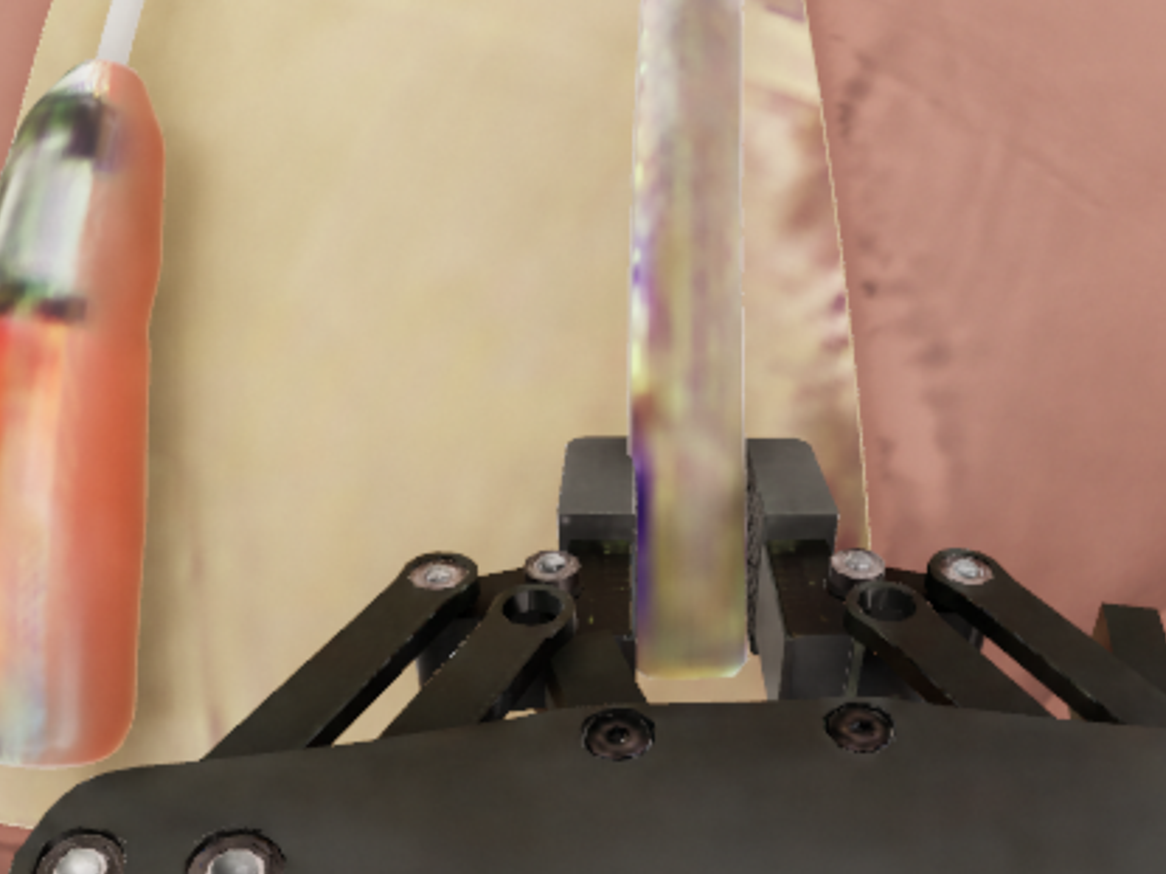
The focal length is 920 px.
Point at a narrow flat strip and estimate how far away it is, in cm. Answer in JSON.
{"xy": [675, 493], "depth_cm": 9.9}
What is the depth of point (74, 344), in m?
0.117
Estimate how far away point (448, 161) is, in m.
0.148
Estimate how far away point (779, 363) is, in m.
0.144
